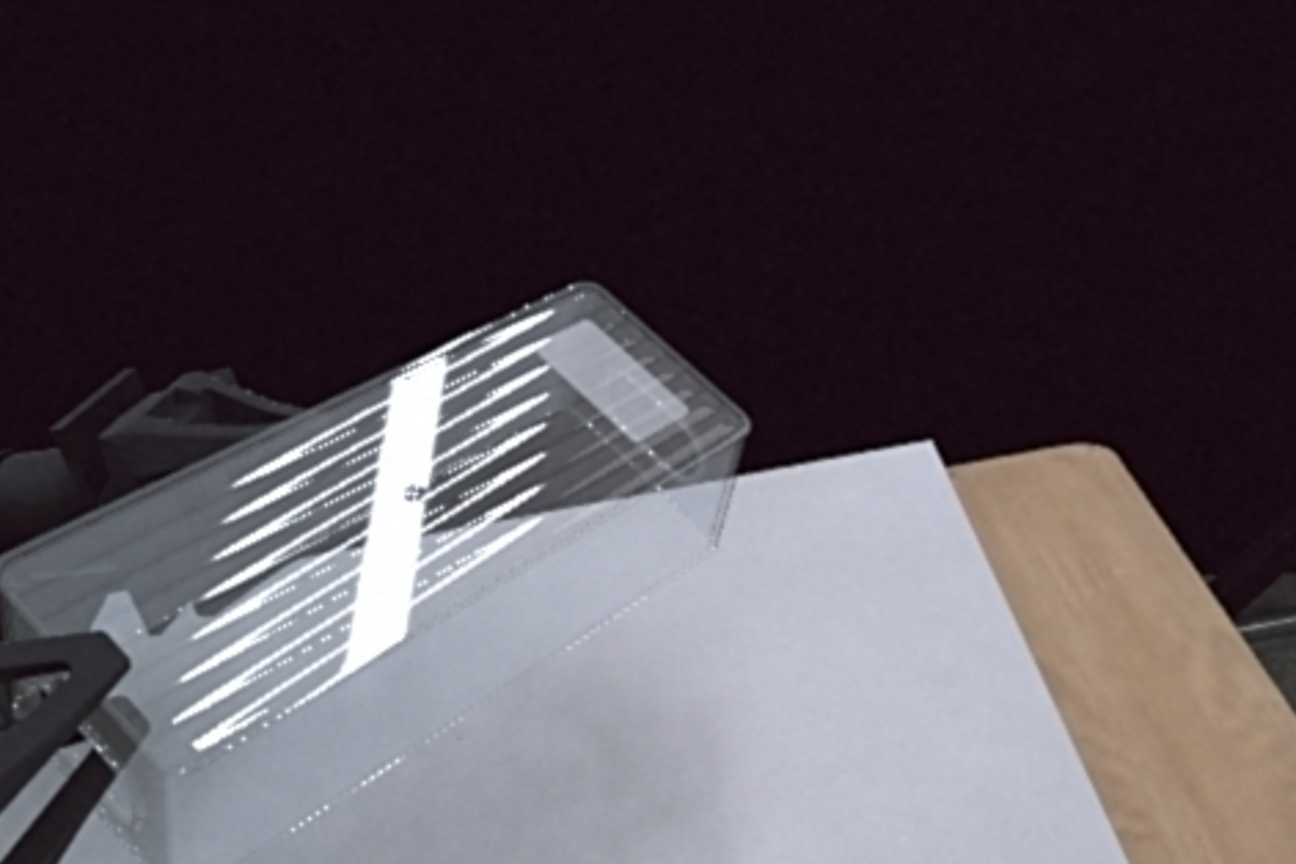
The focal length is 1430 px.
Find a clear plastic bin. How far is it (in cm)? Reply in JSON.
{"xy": [312, 645], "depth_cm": 43.4}
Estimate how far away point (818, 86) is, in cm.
157.2
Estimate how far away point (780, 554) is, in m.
0.765
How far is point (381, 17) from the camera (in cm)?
155.5
